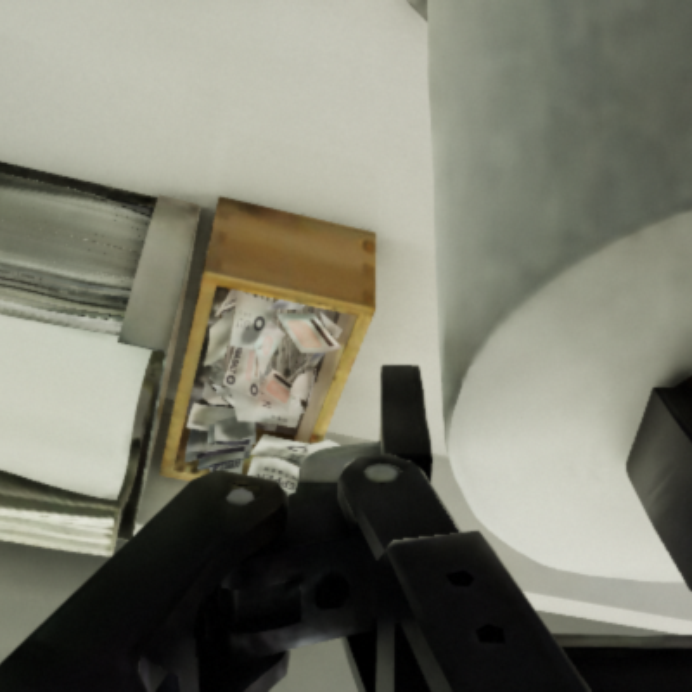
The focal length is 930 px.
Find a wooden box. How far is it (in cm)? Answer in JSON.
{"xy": [196, 448], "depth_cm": 57.4}
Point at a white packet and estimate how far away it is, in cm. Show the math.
Pixel: (270, 410)
Opposite edges: (233, 403), (300, 415)
Apparent size = √((300 − 233)² + (415 − 403)²) = 68 px
Actual size ≈ 4.0 cm
Distance = focal length × actual size / apparent size = 930 × 4.0 / 68 = 54.7 cm
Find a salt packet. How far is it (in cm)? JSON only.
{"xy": [236, 374], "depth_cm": 52.2}
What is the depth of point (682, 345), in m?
0.15
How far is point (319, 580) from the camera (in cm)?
12.0
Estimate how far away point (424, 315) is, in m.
0.56
